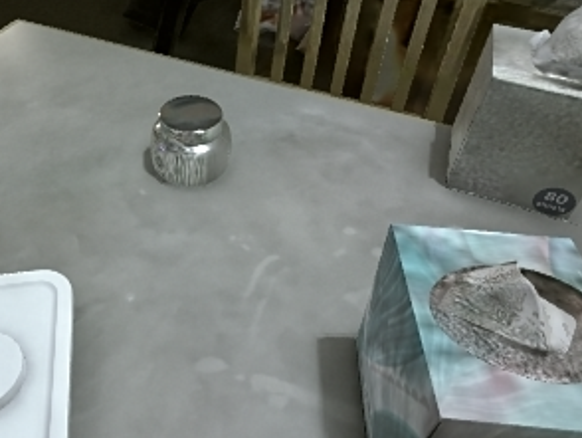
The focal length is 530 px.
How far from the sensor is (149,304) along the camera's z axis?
41.8 cm

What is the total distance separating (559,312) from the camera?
294mm

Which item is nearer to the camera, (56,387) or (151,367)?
(56,387)

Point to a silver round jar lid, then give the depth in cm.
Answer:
[194, 117], 48.5 cm

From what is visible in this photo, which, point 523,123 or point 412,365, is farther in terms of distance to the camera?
point 523,123

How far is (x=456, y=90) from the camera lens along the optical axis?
1.246 metres

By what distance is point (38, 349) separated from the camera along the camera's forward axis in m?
0.347

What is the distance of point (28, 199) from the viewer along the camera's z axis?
0.472 meters

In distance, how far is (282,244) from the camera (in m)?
0.478

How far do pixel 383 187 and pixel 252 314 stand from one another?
0.200m

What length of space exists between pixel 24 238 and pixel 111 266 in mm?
86

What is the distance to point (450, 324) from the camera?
286 millimetres

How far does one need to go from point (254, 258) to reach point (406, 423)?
0.203 m

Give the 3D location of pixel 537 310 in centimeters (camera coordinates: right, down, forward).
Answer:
(11.4, 4.1, 28.0)

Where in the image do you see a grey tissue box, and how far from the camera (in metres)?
(517,139), 0.496 metres

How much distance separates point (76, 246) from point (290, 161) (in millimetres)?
231

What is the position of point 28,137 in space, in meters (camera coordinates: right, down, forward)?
(-0.284, -0.088, 0.529)

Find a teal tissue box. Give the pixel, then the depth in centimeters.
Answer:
(456, 413), 25.6 centimeters

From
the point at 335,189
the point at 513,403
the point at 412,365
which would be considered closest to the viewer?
the point at 513,403

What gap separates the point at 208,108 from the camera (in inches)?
19.60
